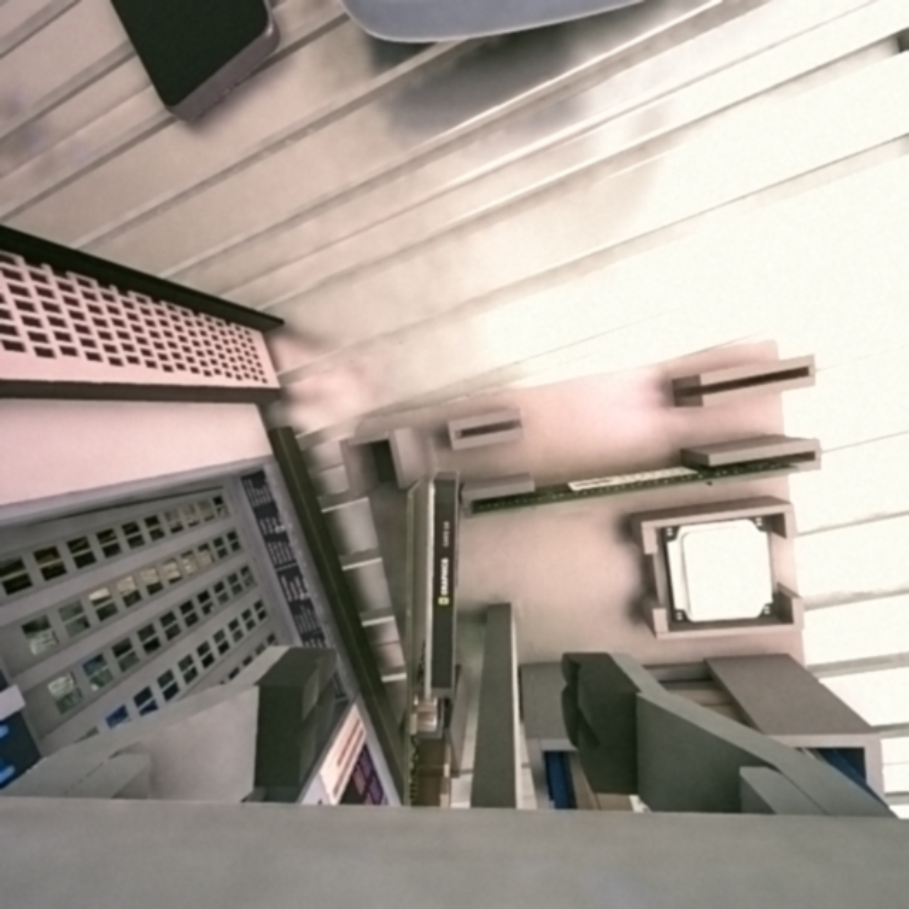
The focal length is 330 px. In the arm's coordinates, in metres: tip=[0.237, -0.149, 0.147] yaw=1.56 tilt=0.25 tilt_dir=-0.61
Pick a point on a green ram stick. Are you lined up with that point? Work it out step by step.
Green ram stick: pixel (600, 485)
Going straight down, the gripper lands at: (481, 522)
Gap right in the picture ≈ 0.056 m
Gap up in the picture ≈ 0.031 m
Picture right, in the arm's axes = (cos(yaw), sin(yaw)) = (cos(1.56), sin(1.56)) = (0.011, 1.000)
Picture up, in the arm's axes = (-sin(yaw), cos(yaw)) = (-1.000, 0.011)
Move = gap right × picture right + gap up × picture up = 0.056 × (0.011, 1.000) + 0.031 × (-1.000, 0.011) = (-0.030, 0.056) m
Target = tip + move = (0.237, -0.149) + (-0.030, 0.056) = (0.207, -0.093) m
Distance to move = √((-0.030)² + 0.056²) = 0.064 m
Lined up (within 0.02 m)? 0.064 ≥ 0.02, so no
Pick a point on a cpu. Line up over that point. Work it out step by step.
Cpu: pixel (706, 554)
Going straight down, the gripper lands at: (481, 522)
Gap right in the picture ≈ 0.110 m
Gap up in the picture ≈ -0.003 m
Picture right, in the arm's axes = (cos(yaw), sin(yaw)) = (cos(1.56), sin(1.56)) = (0.011, 1.000)
Picture up, in the arm's axes = (-sin(yaw), cos(yaw)) = (-1.000, 0.011)
Move = gap right × picture right + gap up × picture up = 0.110 × (0.011, 1.000) + (-0.003) × (-1.000, 0.011) = (0.004, 0.110) m
Target = tip + move = (0.237, -0.149) + (0.004, 0.110) = (0.241, -0.039) m
Distance to move = √(0.004² + 0.110²) = 0.110 m
Lined up to begin with (within 0.02 m)? 0.110 ≥ 0.02, so no
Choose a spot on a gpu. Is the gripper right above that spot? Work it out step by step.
Gpu: pixel (431, 761)
Going straight down, the gripper lands at: (481, 522)
Gap right in the picture ≈ -0.016 m
Gap up in the picture ≈ -0.096 m
Picture right, in the arm's axes = (cos(yaw), sin(yaw)) = (cos(1.56), sin(1.56)) = (0.011, 1.000)
Picture up, in the arm's axes = (-sin(yaw), cos(yaw)) = (-1.000, 0.011)
Move = gap right × picture right + gap up × picture up = -0.016 × (0.011, 1.000) + (-0.096) × (-1.000, 0.011) = (0.096, -0.017) m
Target = tip + move = (0.237, -0.149) + (0.096, -0.017) = (0.333, -0.166) m
Distance to move = √(0.096² + (-0.017)²) = 0.097 m
Lined up (within 0.02 m)? 0.097 ≥ 0.02, so no
